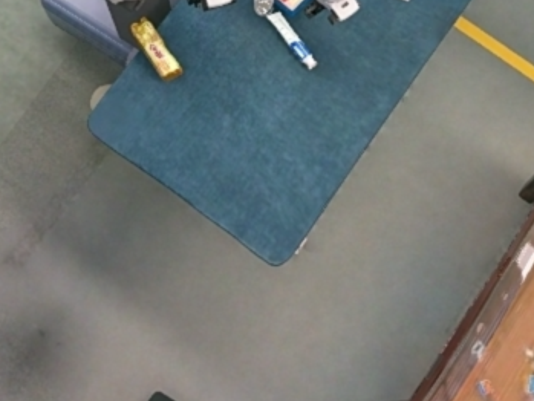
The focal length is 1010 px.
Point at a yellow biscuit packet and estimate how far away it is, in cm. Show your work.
Pixel: (146, 32)
Opposite edges: (137, 23), (174, 77)
Apparent size = sqrt((174 - 137)^2 + (77 - 23)^2) = 65 px
True size ≈ 20.3 cm
Depth = focal length * true size / apparent size = 1010 * 20.3 / 65 = 315.4 cm
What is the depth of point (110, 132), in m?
2.950
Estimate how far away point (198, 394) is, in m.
3.446
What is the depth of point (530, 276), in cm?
278.2
